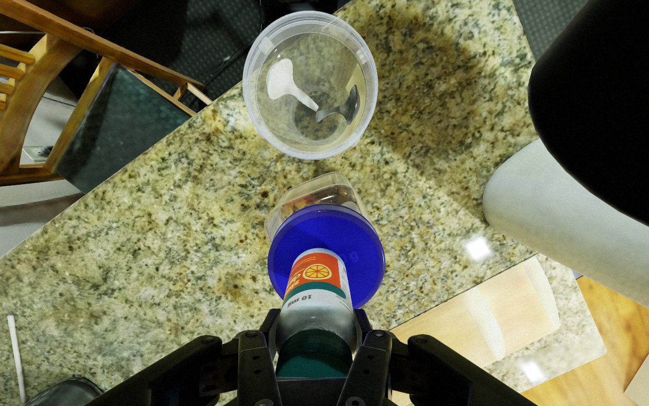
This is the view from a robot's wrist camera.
camera-to-metal spoon located at (351, 106) distance: 238 mm
camera-to-point at (404, 271) distance: 424 mm
camera-to-point at (470, 62) distance: 345 mm
camera-to-small white strip located at (16, 348) distance: 453 mm
camera-to-bottle located at (323, 284) distance: 158 mm
camera-to-point at (420, 35) distance: 336 mm
the metal spoon located at (351, 106) to the small white strip located at (16, 348) dist: 740 mm
